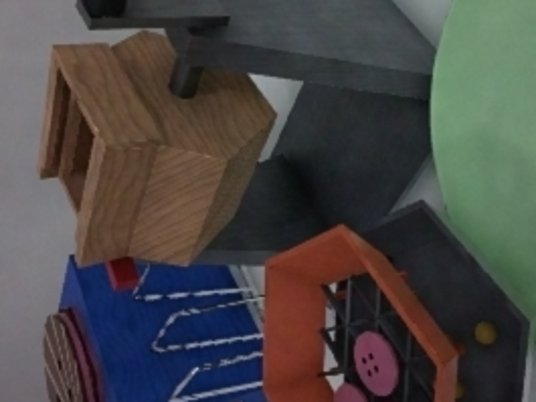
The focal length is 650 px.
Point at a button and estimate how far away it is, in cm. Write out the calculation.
Pixel: (367, 348)
Edges: (364, 332), (388, 393)
Apparent span = √((388 − 364)² + (393 − 332)²) = 66 px
Actual span ≈ 2.3 cm
Depth = focal length × actual span ÷ apparent span = 650 × 2.3 ÷ 66 = 22.7 cm
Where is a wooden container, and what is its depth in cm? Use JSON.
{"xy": [183, 188], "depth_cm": 26.8}
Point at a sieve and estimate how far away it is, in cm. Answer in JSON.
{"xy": [294, 334], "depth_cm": 27.4}
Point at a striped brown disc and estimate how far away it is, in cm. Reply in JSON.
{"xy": [61, 360], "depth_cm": 46.5}
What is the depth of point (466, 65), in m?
0.280
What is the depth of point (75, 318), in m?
0.461
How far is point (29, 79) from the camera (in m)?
0.535
